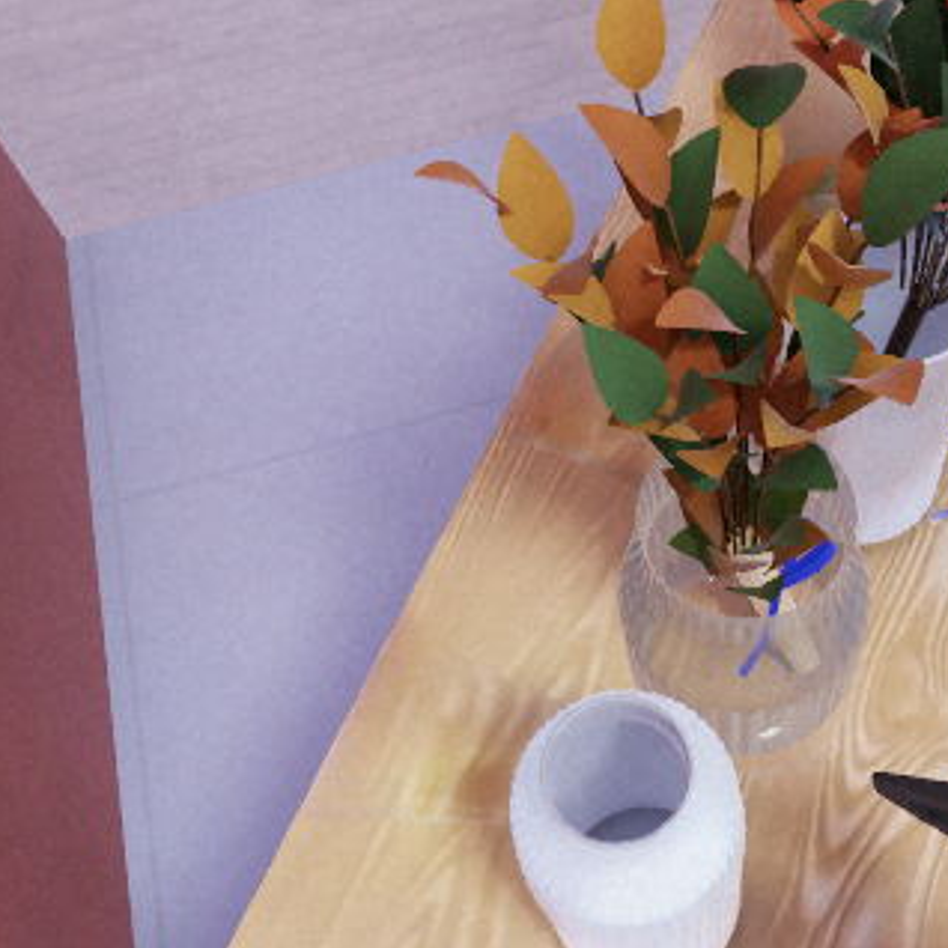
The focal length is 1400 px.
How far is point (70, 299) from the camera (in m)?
1.838
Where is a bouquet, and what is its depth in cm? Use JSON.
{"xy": [672, 323], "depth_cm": 46.4}
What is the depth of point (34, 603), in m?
1.419
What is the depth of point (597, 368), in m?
0.464
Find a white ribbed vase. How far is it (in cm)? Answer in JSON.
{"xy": [615, 767], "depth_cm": 67.4}
